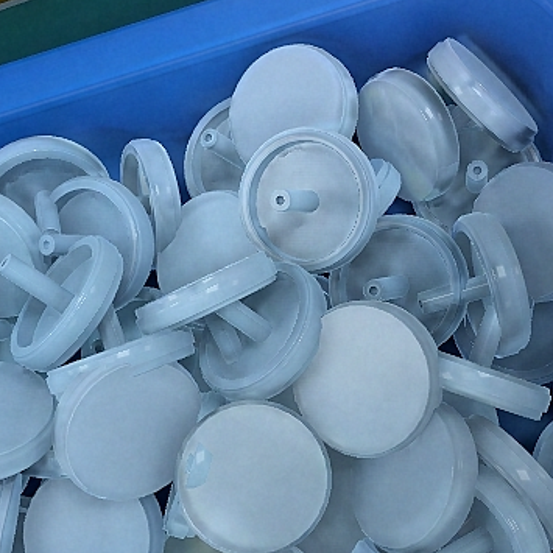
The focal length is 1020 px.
Give me the direct distance from the point at (346, 19) to the point at (514, 327). In mm, please. Format: JSON
Answer:
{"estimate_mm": 84}
Give me the direct distance from the point at (50, 47) to the point at (299, 383). In mm, please. Format: JSON
Answer:
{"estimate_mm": 136}
Give me the direct distance from the point at (95, 136) to the point at (510, 41). In mm, please. Format: JSON
Answer:
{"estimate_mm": 105}
